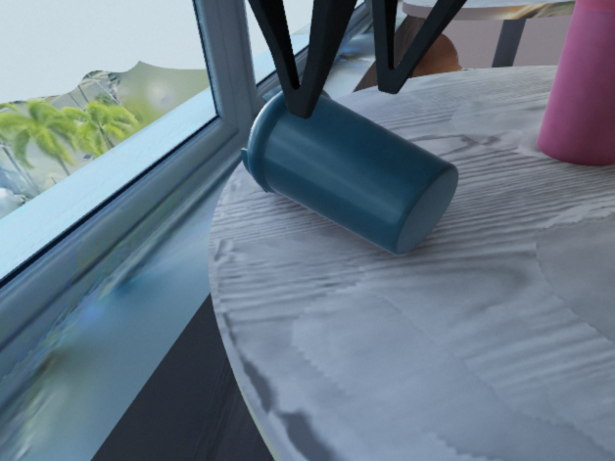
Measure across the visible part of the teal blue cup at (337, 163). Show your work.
Actual size ≈ 12.3 cm
Edge pixels: (273, 129), (440, 218)
Size in pixels = sqrt((440 - 273)^2 + (218 - 129)^2) = 189 px
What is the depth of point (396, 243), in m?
0.203
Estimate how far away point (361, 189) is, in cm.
20.4
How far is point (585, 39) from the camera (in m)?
0.241
